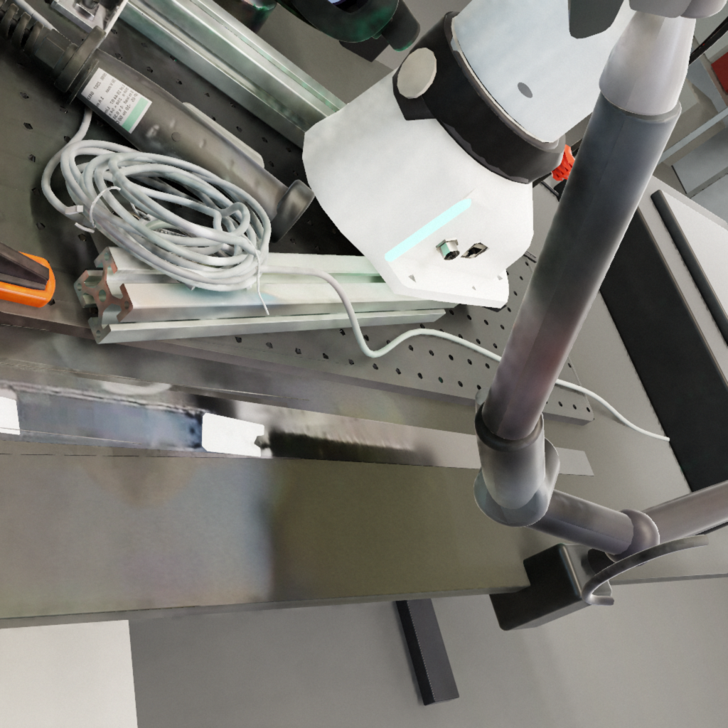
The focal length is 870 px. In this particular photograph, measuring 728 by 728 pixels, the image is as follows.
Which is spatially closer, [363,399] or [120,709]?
[363,399]

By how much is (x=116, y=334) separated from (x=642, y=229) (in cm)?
75.0

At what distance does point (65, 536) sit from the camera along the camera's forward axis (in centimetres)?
41.5

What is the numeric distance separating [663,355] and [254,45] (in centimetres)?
58.6

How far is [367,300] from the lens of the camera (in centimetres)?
60.6

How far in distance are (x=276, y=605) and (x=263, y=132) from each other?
1.262 feet

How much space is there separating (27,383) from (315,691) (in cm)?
105.5

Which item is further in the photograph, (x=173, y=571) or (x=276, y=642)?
(x=276, y=642)

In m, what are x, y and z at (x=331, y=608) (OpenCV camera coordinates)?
(-0.055, 0.415, 1.472)

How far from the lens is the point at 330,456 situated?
57.4 cm

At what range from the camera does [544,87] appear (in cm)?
54.9

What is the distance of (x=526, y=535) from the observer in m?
0.688

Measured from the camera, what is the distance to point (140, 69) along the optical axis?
62.6 centimetres

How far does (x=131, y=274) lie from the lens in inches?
18.67

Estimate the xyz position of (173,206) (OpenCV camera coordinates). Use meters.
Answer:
(-0.126, -0.104, 0.575)

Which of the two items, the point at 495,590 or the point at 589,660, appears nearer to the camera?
the point at 495,590

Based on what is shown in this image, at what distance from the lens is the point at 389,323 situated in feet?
2.223
